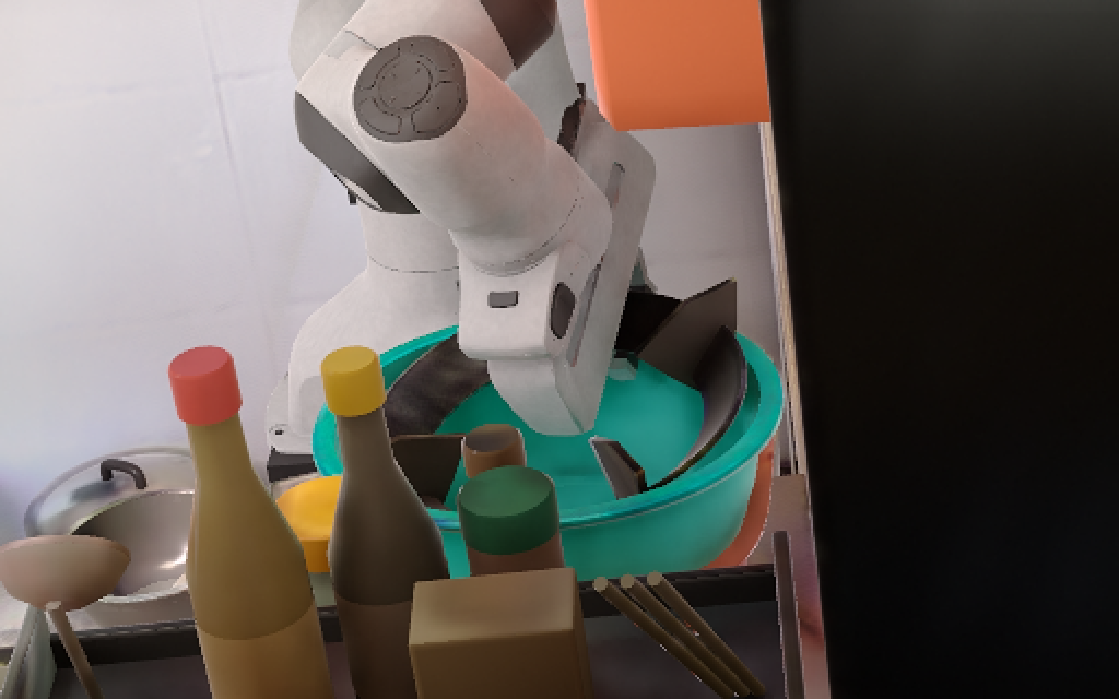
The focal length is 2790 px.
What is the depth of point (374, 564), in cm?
134.2
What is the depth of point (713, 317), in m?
1.719
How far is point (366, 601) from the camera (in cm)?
135.3
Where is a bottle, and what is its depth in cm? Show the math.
Position in the image: (265, 590)
Edge pixels: (187, 539), (286, 518)
Apparent span = sqrt((286 - 187)^2 + (539 - 518)^2) = 101 px
Physical span: about 4.7 cm
Depth = focal length * physical span / apparent span = 2790 * 4.7 / 101 = 129.8 cm
